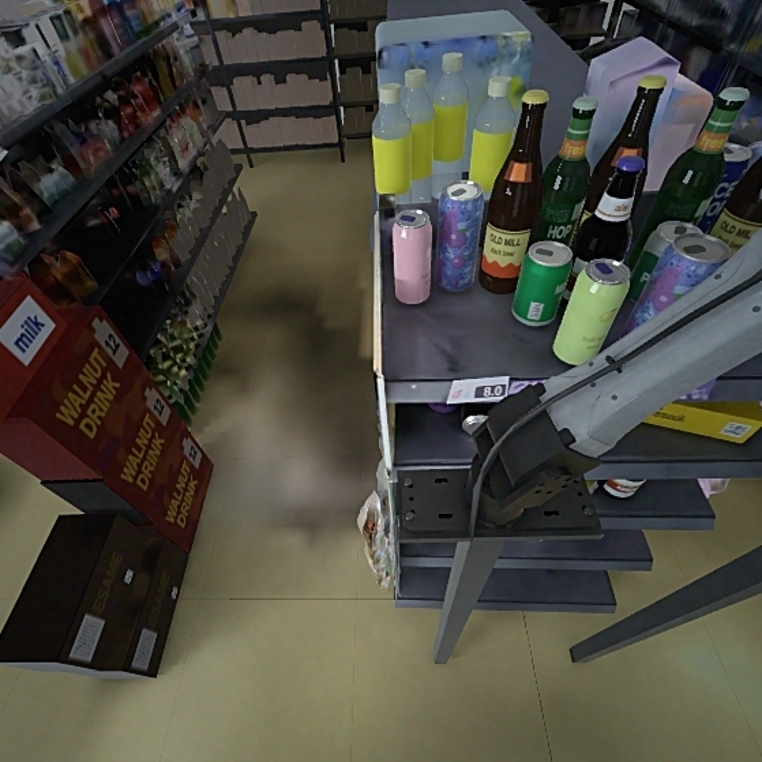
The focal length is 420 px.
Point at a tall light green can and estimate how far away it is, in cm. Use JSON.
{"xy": [590, 286], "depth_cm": 49.9}
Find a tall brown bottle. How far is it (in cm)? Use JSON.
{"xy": [507, 229], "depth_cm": 61.0}
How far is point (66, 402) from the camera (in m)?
1.134
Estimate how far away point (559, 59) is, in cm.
151.3
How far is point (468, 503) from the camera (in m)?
0.445
